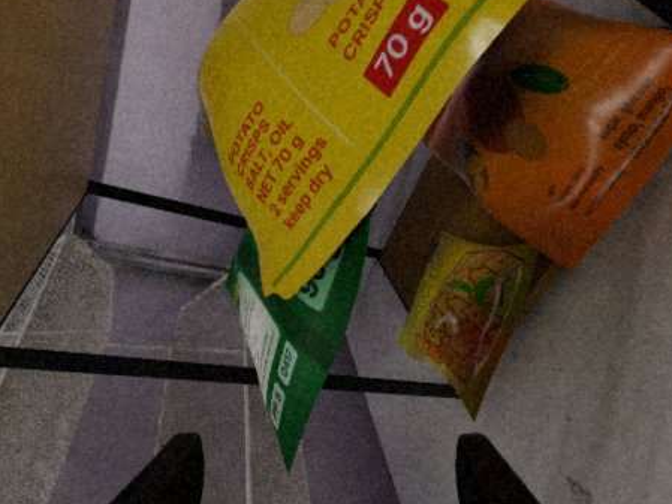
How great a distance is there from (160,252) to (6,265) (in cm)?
37.9

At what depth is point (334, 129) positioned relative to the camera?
0.532 feet

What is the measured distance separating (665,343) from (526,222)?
0.316 feet

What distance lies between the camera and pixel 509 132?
245 mm

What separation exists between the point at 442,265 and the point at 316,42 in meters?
0.20

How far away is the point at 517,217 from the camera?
0.25m

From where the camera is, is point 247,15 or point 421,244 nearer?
point 247,15

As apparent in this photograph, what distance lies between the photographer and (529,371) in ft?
0.97

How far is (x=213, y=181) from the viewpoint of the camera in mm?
535

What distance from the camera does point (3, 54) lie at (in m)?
0.14

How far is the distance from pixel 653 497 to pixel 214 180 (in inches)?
20.20

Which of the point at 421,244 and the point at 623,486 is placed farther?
the point at 421,244

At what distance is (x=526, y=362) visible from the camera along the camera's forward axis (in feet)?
0.99

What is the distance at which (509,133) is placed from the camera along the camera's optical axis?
24.5 cm

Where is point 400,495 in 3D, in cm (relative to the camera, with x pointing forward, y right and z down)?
(40.3, 6.2, 23.2)

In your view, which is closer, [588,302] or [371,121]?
[371,121]

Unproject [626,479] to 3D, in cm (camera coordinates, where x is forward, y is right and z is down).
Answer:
(23.3, 16.2, 12.5)
